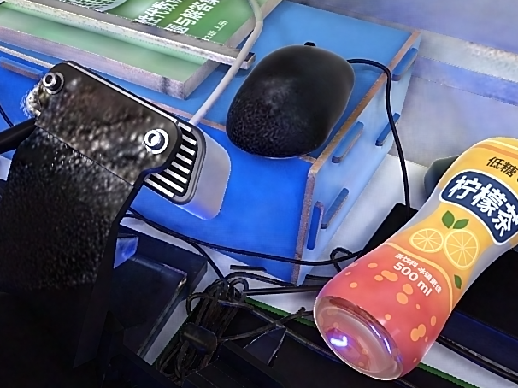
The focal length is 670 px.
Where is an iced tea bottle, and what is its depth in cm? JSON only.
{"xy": [424, 281], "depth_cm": 38.4}
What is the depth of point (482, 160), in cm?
43.9
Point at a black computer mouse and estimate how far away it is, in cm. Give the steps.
Pixel: (295, 114)
Endpoints: (247, 76), (332, 129)
Apparent span = √((332 - 247)² + (129 - 76)²) = 100 px
Real span ≈ 6.3 cm
Depth = focal length × real span / apparent span = 670 × 6.3 / 100 = 42.2 cm
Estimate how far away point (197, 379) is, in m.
0.212
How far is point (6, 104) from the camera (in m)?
0.555
